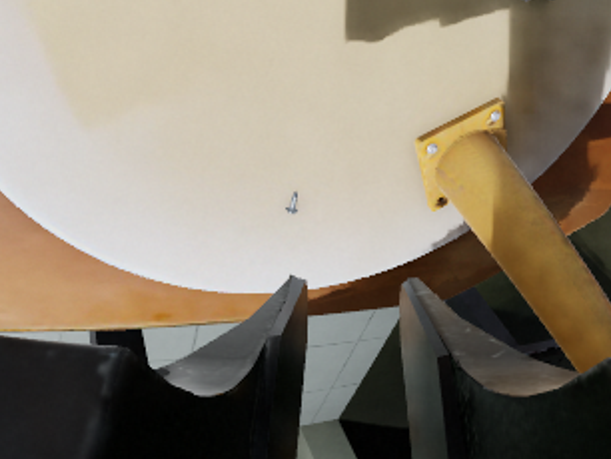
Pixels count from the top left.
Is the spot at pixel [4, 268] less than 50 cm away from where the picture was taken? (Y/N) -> Y
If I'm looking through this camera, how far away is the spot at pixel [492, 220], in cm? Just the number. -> 26.9
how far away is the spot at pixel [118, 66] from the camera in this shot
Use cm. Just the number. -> 19.7
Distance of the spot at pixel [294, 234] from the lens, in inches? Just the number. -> 11.8
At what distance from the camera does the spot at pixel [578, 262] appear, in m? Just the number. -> 0.246
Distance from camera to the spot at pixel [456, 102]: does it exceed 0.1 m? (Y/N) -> Y
